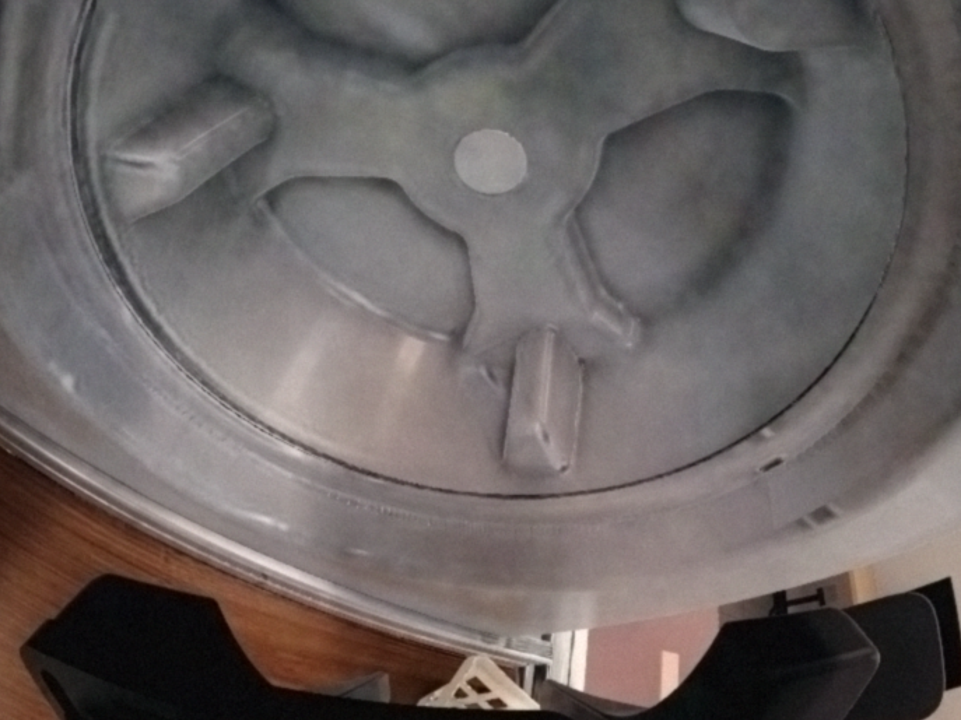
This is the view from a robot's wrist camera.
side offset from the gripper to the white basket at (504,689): 0.016 metres to the right.
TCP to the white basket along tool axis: 0.085 metres.
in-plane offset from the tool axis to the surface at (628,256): 0.070 metres to the right / 0.131 metres up.
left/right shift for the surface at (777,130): 0.115 metres to the right.
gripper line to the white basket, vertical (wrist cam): 0.107 metres down.
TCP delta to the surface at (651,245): 0.079 metres to the right / 0.136 metres up / 0.097 metres forward.
